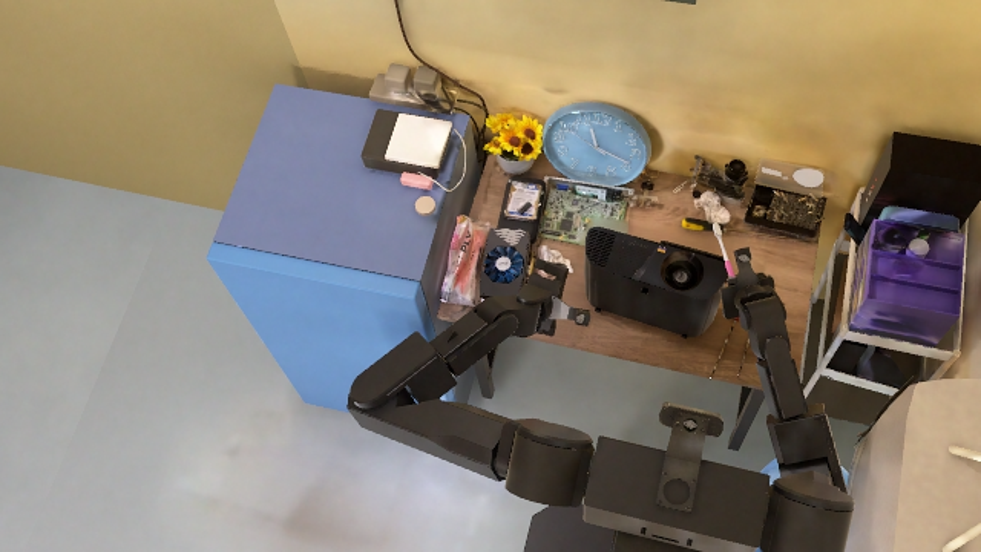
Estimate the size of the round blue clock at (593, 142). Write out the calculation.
True size ≈ 25.1 cm
Endpoints: (542, 134), (651, 151)
Size in the image = √((651 − 542)² + (151 − 134)²) = 110 px
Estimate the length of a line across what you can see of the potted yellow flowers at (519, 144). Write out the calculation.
True size ≈ 12.1 cm
Endpoints: (490, 141), (540, 147)
Size in the image = √((540 − 490)² + (147 − 141)²) = 50 px
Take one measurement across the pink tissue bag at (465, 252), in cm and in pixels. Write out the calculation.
True size ≈ 21.2 cm
Endpoints: (457, 303), (472, 217)
Size in the image = √((472 − 457)² + (303 − 217)²) = 87 px
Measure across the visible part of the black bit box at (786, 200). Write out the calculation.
True size ≈ 15.9 cm
Endpoints: (780, 231), (795, 164)
Size in the image = √((795 − 780)² + (231 − 164)²) = 69 px
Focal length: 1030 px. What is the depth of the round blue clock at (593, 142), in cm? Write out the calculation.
Depth = focal length × true size / size in the image = 1030 × 25.1 / 110 = 235.0 cm
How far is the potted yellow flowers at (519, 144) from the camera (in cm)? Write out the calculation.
Depth = focal length × true size / size in the image = 1030 × 12.1 / 50 = 249.3 cm
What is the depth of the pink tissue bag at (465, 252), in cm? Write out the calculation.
Depth = focal length × true size / size in the image = 1030 × 21.2 / 87 = 251.0 cm
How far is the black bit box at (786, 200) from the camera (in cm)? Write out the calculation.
Depth = focal length × true size / size in the image = 1030 × 15.9 / 69 = 237.3 cm
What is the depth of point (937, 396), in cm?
184.6
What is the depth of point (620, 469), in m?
1.550
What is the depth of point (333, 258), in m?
2.233
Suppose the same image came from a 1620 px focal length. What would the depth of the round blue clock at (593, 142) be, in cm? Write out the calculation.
Depth = focal length × true size / size in the image = 1620 × 25.1 / 110 = 369.7 cm
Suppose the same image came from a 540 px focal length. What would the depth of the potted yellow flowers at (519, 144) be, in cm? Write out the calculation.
Depth = focal length × true size / size in the image = 540 × 12.1 / 50 = 130.7 cm
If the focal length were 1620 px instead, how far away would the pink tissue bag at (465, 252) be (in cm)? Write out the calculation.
Depth = focal length × true size / size in the image = 1620 × 21.2 / 87 = 394.8 cm
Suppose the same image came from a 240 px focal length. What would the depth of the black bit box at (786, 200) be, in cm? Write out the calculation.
Depth = focal length × true size / size in the image = 240 × 15.9 / 69 = 55.3 cm
